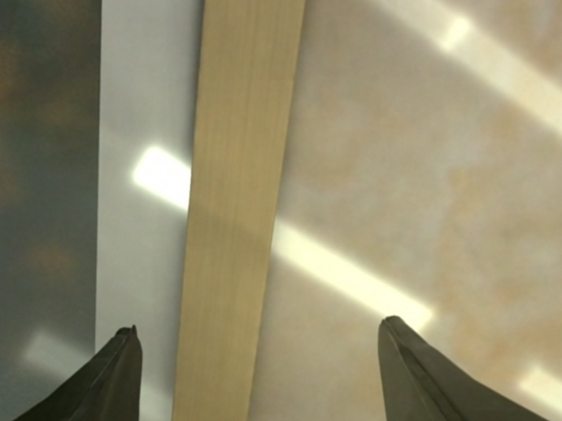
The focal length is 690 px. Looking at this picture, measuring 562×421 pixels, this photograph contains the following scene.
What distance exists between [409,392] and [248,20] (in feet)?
0.307

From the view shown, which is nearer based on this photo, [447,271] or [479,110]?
[479,110]

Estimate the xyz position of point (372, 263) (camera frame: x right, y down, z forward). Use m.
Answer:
(0.028, 0.016, 0.215)

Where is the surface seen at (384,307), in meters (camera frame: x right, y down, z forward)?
(0.033, 0.031, 0.222)

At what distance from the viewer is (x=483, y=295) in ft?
0.721

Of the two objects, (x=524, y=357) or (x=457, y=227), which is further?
(x=524, y=357)

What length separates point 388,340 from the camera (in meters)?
0.135

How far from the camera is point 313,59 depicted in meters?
0.187

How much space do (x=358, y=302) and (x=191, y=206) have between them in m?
0.068

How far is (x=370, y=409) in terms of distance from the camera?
24.0 cm

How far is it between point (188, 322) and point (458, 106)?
0.323 feet

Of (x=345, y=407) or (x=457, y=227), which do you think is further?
(x=345, y=407)

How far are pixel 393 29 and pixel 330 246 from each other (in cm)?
6.7

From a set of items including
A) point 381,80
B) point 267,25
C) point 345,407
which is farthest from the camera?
point 345,407

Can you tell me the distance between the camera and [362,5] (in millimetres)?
181

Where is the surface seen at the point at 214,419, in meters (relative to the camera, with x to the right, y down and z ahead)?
(-0.021, 0.065, 0.217)

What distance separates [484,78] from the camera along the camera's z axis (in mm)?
190

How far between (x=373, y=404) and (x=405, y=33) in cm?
12.7

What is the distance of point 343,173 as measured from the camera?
0.202 metres

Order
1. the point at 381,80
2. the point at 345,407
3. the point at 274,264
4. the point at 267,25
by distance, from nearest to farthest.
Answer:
the point at 267,25 → the point at 381,80 → the point at 274,264 → the point at 345,407

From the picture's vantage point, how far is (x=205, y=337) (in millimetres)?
203

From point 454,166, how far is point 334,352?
74 mm

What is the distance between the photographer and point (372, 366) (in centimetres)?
23.2
